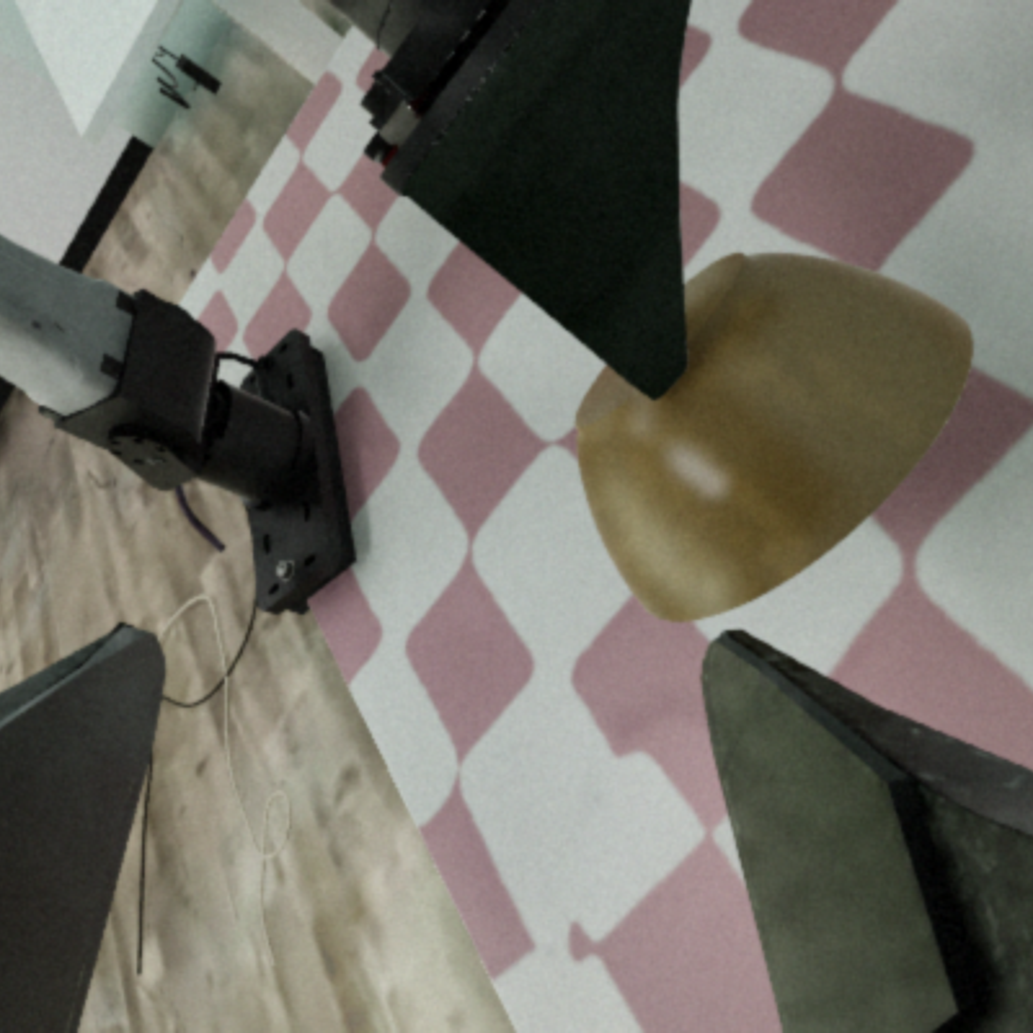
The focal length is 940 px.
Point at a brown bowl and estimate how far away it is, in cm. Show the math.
Position in the image: (822, 450)
Edge pixels: (614, 562), (895, 281)
Size in the image = √((895 - 614)² + (562 - 281)²) = 397 px
Physical size ≈ 10.2 cm
Distance = focal length · physical size / size in the image = 940 · 10.2 / 397 = 24.2 cm
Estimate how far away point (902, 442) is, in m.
0.220
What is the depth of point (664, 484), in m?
0.241
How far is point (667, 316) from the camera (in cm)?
22.8
